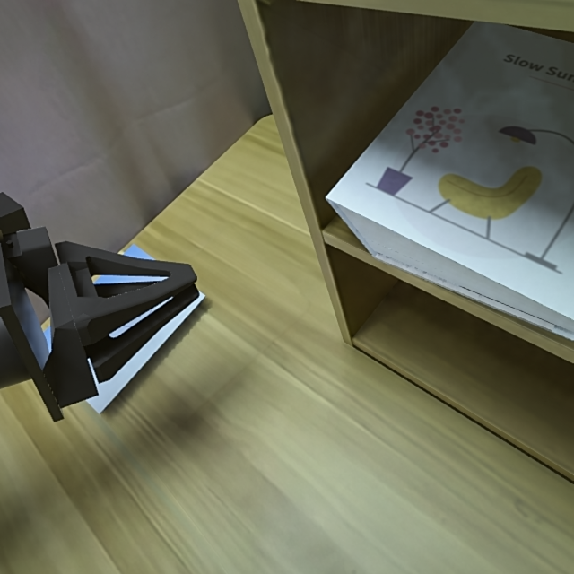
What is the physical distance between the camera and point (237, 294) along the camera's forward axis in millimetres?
503

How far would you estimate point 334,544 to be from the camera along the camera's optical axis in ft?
1.127

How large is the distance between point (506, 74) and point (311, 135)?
0.450 ft

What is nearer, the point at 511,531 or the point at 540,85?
the point at 540,85

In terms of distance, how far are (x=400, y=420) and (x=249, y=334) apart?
17.1 centimetres

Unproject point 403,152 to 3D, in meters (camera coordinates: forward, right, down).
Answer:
(0.260, 0.067, -0.077)

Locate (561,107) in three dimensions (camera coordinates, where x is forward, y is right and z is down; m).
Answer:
(0.262, 0.159, -0.104)

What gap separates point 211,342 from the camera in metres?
0.476

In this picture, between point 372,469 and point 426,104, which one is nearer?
point 426,104

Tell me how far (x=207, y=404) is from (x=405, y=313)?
0.207 meters

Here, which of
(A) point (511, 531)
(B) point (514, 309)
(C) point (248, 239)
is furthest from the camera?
(C) point (248, 239)

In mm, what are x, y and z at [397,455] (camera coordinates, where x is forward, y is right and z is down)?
(367, 90, 136)

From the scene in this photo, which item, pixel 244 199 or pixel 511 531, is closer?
pixel 511 531

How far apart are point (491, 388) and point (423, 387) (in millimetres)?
52

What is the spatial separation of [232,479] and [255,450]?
3.0 centimetres

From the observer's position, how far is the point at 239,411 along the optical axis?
1.393 feet

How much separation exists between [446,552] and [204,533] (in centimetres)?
18.7

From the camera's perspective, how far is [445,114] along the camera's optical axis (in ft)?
0.888

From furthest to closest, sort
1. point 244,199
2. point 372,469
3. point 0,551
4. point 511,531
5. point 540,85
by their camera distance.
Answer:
1. point 244,199
2. point 0,551
3. point 372,469
4. point 511,531
5. point 540,85

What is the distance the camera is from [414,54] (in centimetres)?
28.4

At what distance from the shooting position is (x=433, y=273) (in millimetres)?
248

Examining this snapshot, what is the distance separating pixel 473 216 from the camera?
0.768 ft

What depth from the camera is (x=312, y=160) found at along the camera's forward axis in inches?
9.95
